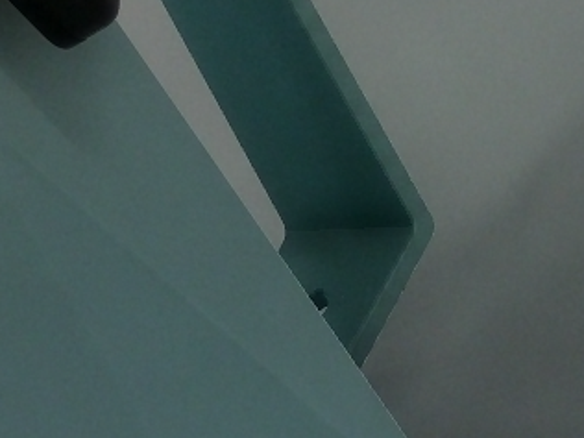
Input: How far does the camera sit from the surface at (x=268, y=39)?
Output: About 22.2 inches.
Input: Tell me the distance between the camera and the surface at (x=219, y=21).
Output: About 22.3 inches.
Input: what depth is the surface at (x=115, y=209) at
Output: About 19.8 inches.
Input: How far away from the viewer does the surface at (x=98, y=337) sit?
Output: About 19.6 inches.
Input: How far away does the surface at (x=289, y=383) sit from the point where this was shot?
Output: About 20.6 inches.
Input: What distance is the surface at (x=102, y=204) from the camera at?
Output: About 19.7 inches.
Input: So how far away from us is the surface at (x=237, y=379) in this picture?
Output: About 20.3 inches.
